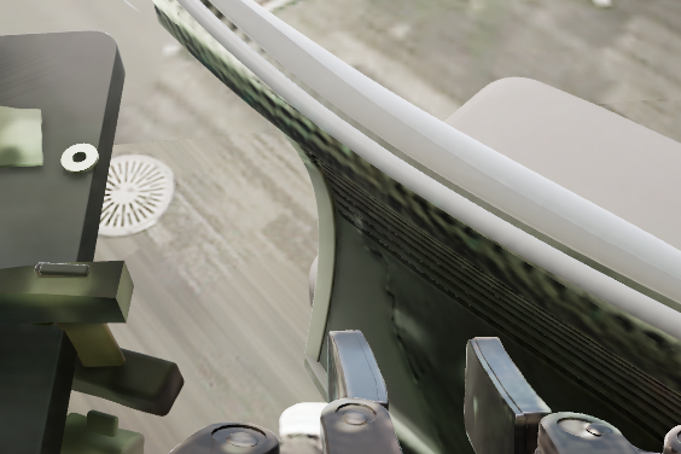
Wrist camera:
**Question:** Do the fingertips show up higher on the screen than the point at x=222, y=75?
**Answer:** No.

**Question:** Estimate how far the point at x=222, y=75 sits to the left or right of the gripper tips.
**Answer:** That's 2.5 in to the left.

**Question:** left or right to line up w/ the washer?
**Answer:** The answer is left.

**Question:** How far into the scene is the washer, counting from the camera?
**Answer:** Estimated at 15.7 in.

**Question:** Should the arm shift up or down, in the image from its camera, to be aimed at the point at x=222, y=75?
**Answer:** Up, in the camera frame.

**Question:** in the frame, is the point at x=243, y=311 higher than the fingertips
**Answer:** Yes.

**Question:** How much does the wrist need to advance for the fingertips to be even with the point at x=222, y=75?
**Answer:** The point at x=222, y=75: 8.9 in.

